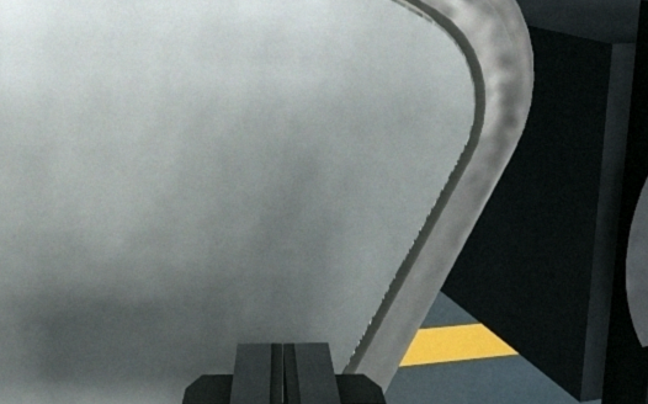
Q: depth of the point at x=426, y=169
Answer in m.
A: About 0.177 meters.
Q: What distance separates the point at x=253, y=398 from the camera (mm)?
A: About 129 millimeters from the camera.
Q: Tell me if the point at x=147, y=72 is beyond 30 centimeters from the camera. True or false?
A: false
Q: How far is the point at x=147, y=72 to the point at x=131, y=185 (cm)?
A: 1.8 centimeters
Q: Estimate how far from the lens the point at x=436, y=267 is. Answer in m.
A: Around 0.183 meters.
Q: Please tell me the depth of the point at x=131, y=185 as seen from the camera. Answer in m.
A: 0.159 meters, roughly.
